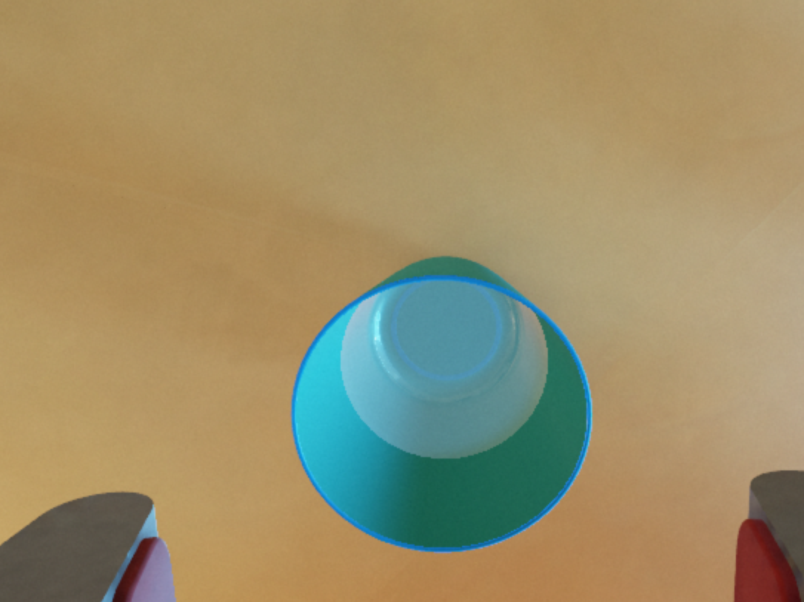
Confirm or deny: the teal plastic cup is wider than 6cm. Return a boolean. true
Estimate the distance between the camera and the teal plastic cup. 23.3cm
